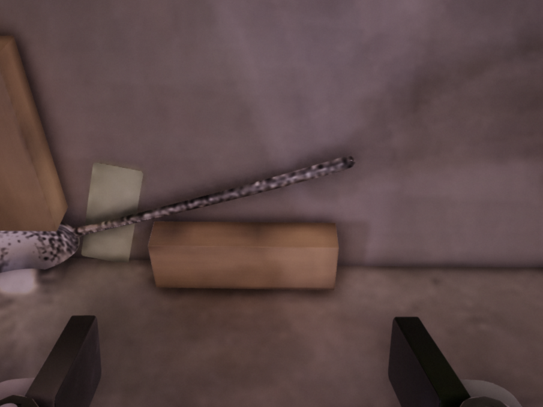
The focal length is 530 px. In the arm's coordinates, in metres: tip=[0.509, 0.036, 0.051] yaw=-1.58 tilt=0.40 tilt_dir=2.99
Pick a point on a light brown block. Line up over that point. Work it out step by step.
Light brown block: pixel (204, 262)
Going straight down, the gripper lands at: (251, 202)
Gap right in the image: about -0.019 m
Gap up in the image: about -0.019 m
Image right, in the arm's axes = (cos(yaw), sin(yaw)) = (cos(-1.58), sin(-1.58)) = (-0.009, -1.000)
Image up, in the arm's axes = (-sin(yaw), cos(yaw)) = (1.000, -0.009)
Move = gap right * image right + gap up * image up = -0.019 * (-0.009, -1.000) + (-0.019) * (1.000, -0.009) = (-0.019, 0.019) m
Target = tip + move = (0.509, 0.036) + (-0.019, 0.019) = (0.490, 0.055) m
Length of the move = sqrt((-0.019)^2 + 0.019^2) = 0.027 m
Lined up already (within 0.02 m)? 0.027 >= 0.02, so no
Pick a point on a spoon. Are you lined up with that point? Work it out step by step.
Spoon: pixel (48, 246)
Going straight down, the gripper lands at: (251, 202)
Gap right in the image: about -0.089 m
Gap up in the image: about -0.028 m
Image right, in the arm's axes = (cos(yaw), sin(yaw)) = (cos(-1.58), sin(-1.58)) = (-0.009, -1.000)
Image up, in the arm's axes = (-sin(yaw), cos(yaw)) = (1.000, -0.009)
Move = gap right * image right + gap up * image up = -0.089 * (-0.009, -1.000) + (-0.028) * (1.000, -0.009) = (-0.027, 0.089) m
Target = tip + move = (0.509, 0.036) + (-0.027, 0.089) = (0.482, 0.125) m
Length of the move = sqrt((-0.027)^2 + 0.089^2) = 0.093 m
Lined up (within 0.02 m)? 0.093 >= 0.02, so no
